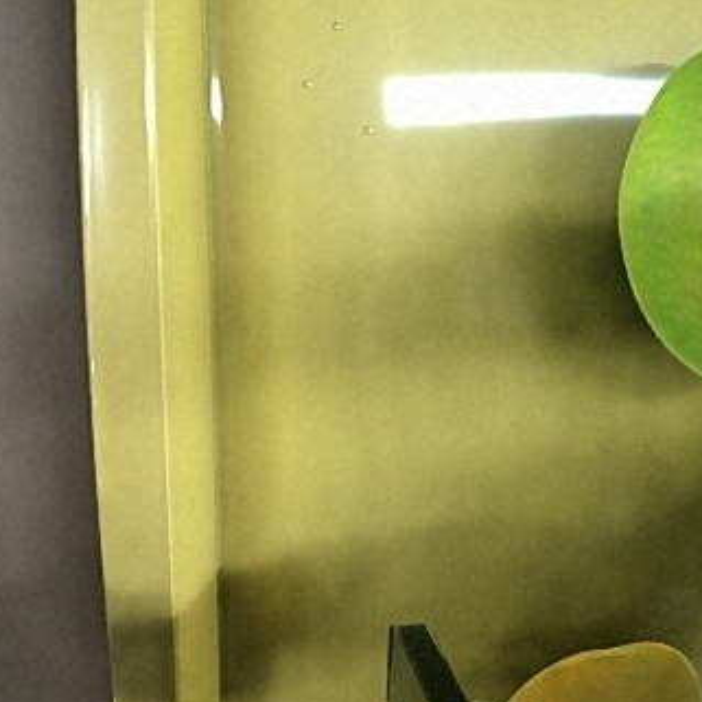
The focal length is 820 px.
**Between the spot at pixel (239,392) and the spot at pixel (353,237), how far is it? Use centimeters. Format: JSON**
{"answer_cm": 4.3}

**Between the spot at pixel (578,379) and the spot at pixel (381,73), how far is it? Use centimeters. Format: JSON**
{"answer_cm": 8.5}

**Between the spot at pixel (130,263) and the spot at pixel (125,20), how far is it? Use centimeters. Format: JSON**
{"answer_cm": 4.5}

**Let me know the depth of the spot at pixel (130,263). Use centimeters. Format: JSON**
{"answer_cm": 14.5}

**What's the camera's distance to the spot at pixel (578,379)? Use centimeters. Format: JSON**
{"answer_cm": 19.6}

